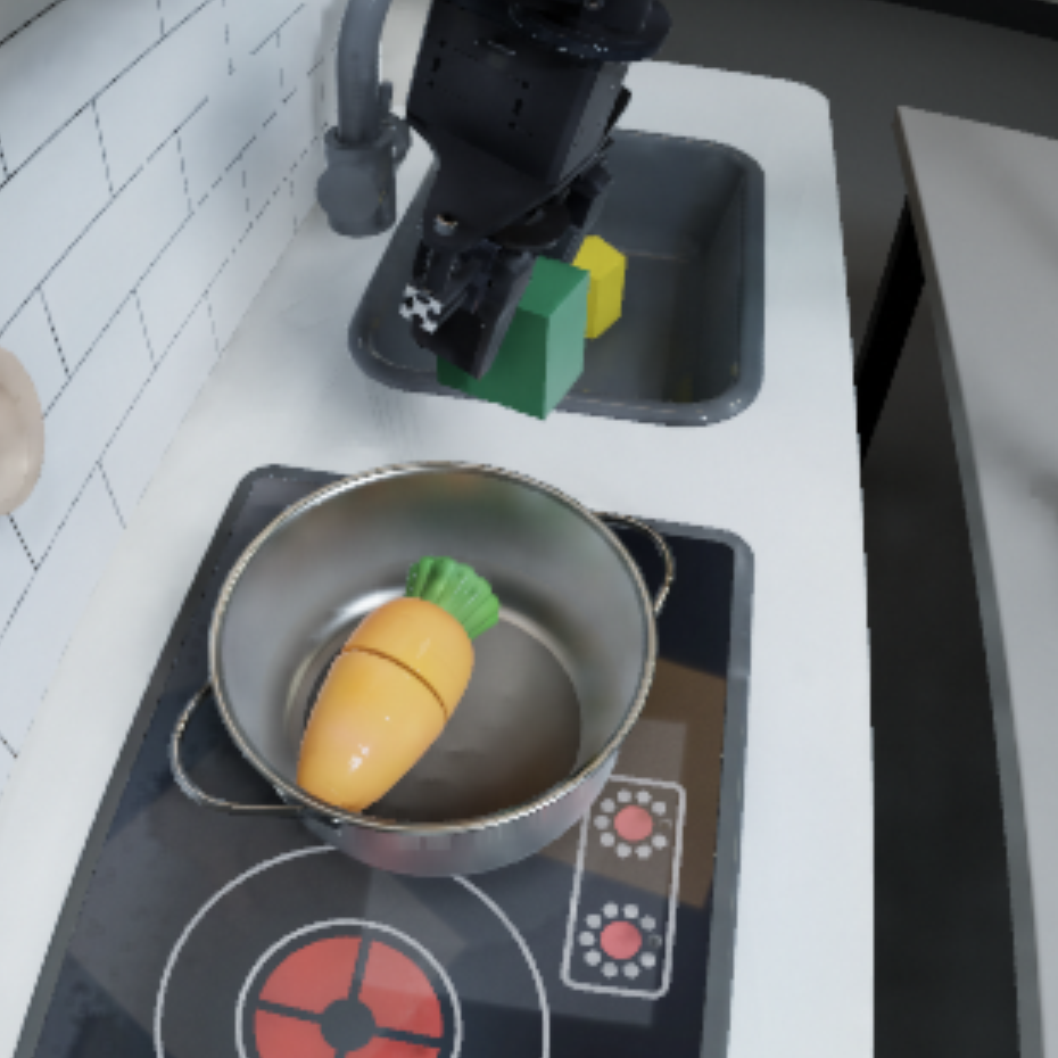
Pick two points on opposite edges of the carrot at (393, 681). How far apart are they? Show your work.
True span ~ 3.5 cm
Edge pixels: (343, 648), (446, 717)
Span in pixels = sqrt((446 - 343)**2 + (717 - 648)**2) = 124 px
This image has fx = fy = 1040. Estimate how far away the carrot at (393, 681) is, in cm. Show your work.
Distance from the camera = focal length * true span / span in pixels = 1040 * 3.5 / 124 = 29.4 cm
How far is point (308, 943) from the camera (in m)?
0.256
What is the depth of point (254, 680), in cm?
28.6
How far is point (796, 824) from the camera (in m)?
0.302
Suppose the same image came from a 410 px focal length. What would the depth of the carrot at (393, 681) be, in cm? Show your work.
Distance from the camera = focal length * true span / span in pixels = 410 * 3.5 / 124 = 11.6 cm
